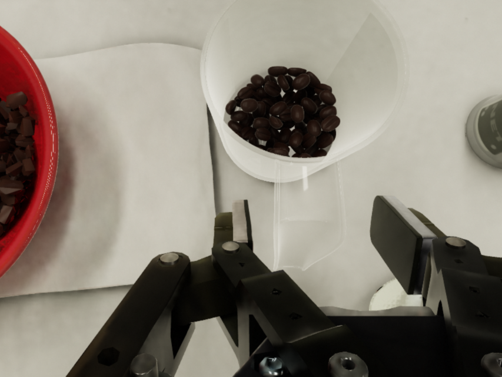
Which is closer to the gripper's jaws: the spot at 208,167, or the spot at 196,115? The spot at 208,167.
how far left-right is the spot at 279,102 relative to the hand
Measure in cm. Left: 0.4 centimetres.
Quick check: fingertips to the spot at 279,102, along the approach axis, how far, in cm? 8.0 centimetres.
The spot at 279,102 relative to the end effector axis, up/down, as seen from the wrist camera, in cm? Up: 3.4 centimetres.
